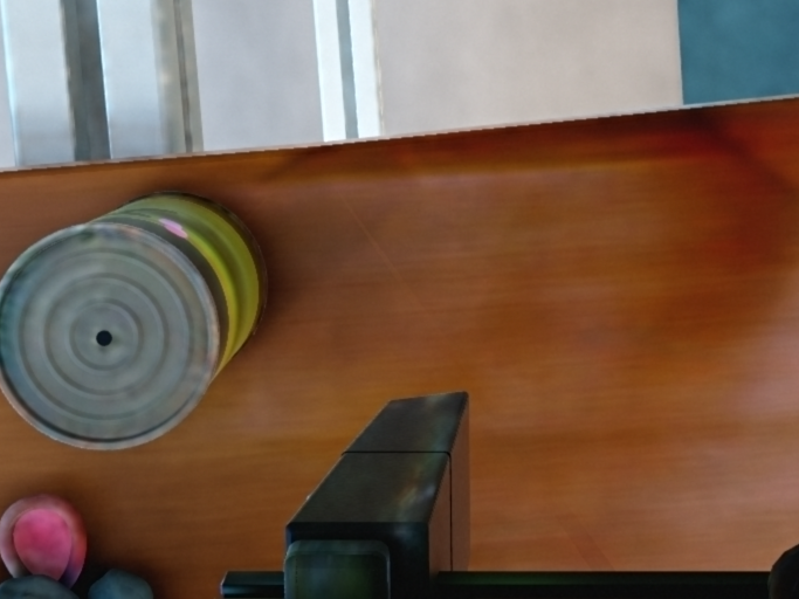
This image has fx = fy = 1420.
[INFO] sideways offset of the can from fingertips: 0.093 m to the left
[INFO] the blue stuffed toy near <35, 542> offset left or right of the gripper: 0.126 m to the left
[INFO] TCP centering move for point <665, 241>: 0.015 m to the right, 0.001 m up
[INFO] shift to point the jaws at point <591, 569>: 0.002 m to the left, 0.075 m down
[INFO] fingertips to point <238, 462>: 0.152 m
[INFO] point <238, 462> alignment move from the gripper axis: 0.083 m to the left, 0.049 m down
